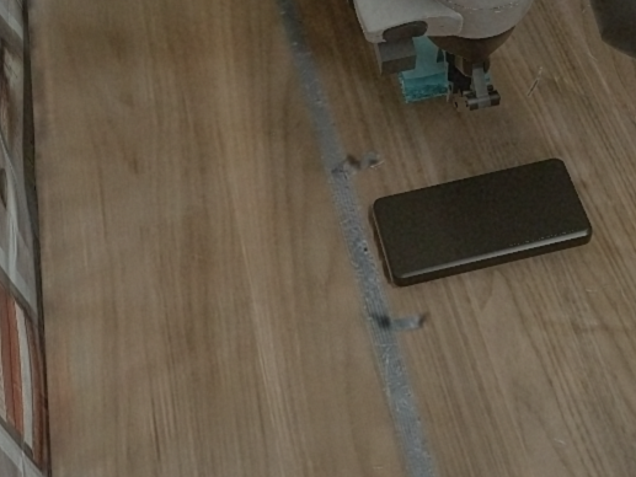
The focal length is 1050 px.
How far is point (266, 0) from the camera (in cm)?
106.7
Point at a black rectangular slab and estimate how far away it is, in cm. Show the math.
Position in the image: (503, 226)
Opposite edges: (381, 244), (580, 198)
Size in pixels = sqrt((580 - 381)^2 + (244 - 198)^2) = 204 px
Physical size ≈ 16.9 cm
Distance = focal length * physical size / size in pixels = 1050 * 16.9 / 204 = 87.0 cm
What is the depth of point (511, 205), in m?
0.874
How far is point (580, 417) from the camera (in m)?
0.780
